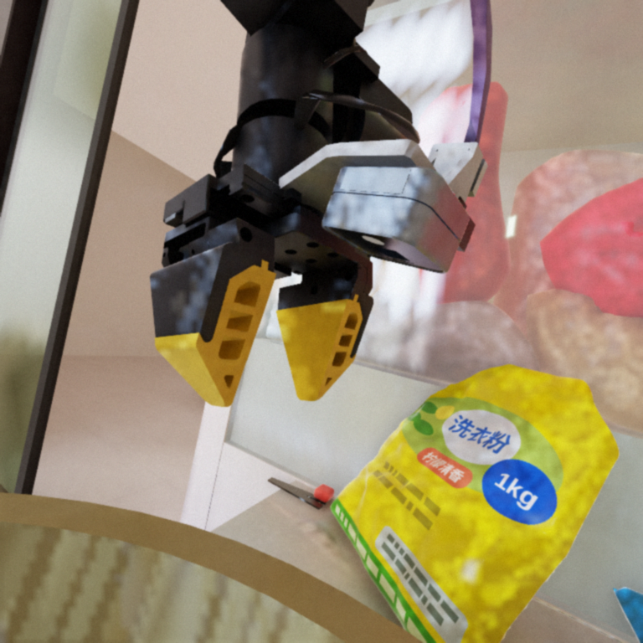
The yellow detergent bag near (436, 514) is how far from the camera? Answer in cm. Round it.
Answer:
21 cm
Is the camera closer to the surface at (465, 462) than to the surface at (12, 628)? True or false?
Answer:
false
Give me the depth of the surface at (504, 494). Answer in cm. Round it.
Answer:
19 cm
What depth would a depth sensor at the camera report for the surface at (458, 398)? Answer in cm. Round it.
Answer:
28 cm
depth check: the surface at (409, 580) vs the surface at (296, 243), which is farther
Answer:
the surface at (409, 580)
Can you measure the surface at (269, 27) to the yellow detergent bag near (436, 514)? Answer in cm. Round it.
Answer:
31 cm
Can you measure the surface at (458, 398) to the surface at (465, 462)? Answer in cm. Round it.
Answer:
7 cm
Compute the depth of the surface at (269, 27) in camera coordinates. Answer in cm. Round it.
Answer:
17 cm
